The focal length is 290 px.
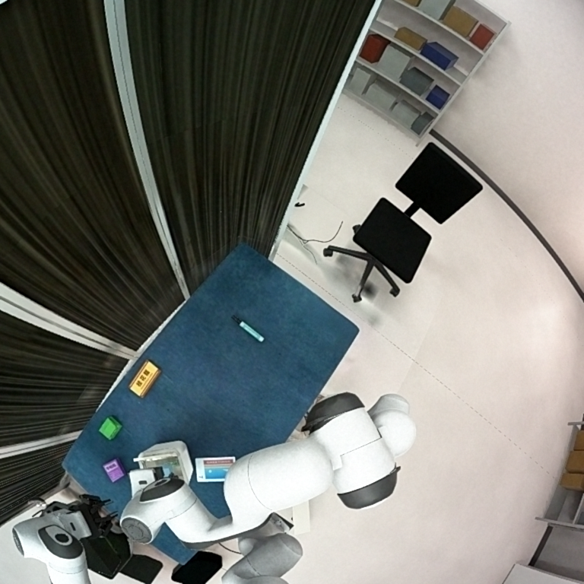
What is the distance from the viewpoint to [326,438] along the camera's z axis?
0.425m

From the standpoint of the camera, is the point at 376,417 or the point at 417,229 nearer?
the point at 376,417

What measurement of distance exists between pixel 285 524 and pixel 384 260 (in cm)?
141.1

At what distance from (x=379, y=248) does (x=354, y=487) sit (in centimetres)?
143.2

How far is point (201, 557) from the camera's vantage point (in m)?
1.177

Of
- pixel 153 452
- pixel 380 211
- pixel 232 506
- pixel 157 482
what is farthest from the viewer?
pixel 380 211

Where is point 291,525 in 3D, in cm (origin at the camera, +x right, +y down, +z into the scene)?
(-0.1, 86.8, 85.6)

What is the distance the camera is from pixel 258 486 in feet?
1.207

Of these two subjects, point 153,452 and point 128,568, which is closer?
point 153,452

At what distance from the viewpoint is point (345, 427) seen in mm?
430

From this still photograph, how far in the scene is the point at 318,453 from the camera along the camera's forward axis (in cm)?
38.7

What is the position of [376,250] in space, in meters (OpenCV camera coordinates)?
(0.481, -0.237, 1.625)

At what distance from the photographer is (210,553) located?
1242 mm

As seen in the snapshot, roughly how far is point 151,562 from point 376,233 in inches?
85.42

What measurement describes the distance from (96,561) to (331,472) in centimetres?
127.5

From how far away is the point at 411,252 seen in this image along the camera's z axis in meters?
1.682

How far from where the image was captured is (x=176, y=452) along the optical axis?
0.736 metres

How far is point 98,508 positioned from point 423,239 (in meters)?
2.053

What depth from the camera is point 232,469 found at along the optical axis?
1.353 feet

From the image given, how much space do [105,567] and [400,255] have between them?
7.301 feet

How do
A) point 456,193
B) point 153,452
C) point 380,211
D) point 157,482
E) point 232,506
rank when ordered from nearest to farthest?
point 232,506
point 157,482
point 153,452
point 456,193
point 380,211

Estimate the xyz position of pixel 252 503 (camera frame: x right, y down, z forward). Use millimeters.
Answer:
(-61, 326, 368)

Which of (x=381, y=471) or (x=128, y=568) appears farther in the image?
(x=128, y=568)
